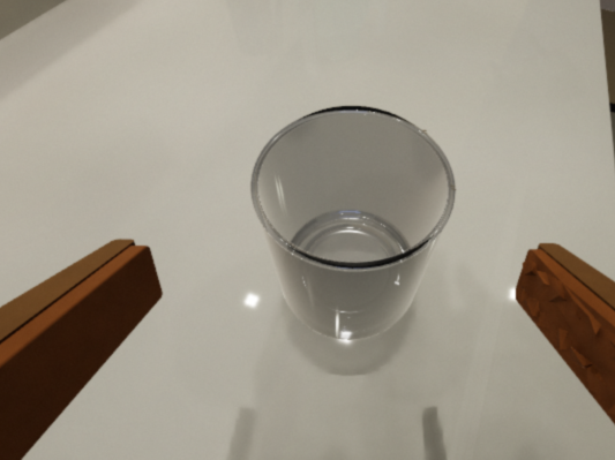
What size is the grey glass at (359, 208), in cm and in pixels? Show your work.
True size ≈ 9.9 cm
Opposite edges: (325, 108), (398, 320)
Size in the image = √((398 − 325)² + (320 − 108)²) = 224 px
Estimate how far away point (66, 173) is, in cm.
22.0
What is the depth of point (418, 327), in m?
0.171
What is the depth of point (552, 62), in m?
0.298
